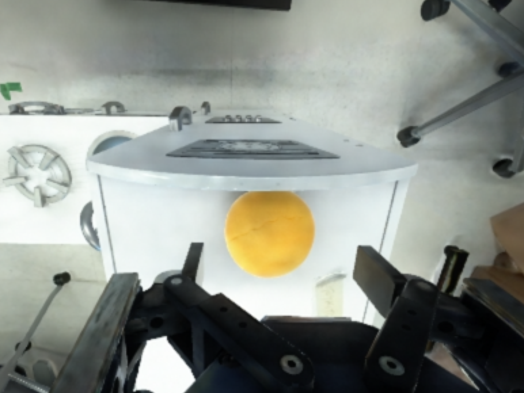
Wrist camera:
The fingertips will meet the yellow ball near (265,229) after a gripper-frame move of 0.6 cm to the left, 1.1 cm up and 0.6 cm forward.
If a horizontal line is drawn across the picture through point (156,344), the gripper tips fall above it.
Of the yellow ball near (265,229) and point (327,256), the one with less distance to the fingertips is the yellow ball near (265,229).
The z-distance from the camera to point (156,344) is 29.1 cm.
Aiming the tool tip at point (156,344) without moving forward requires 10.6 cm to the left and 14.9 cm down.
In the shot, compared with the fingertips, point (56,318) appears lower.
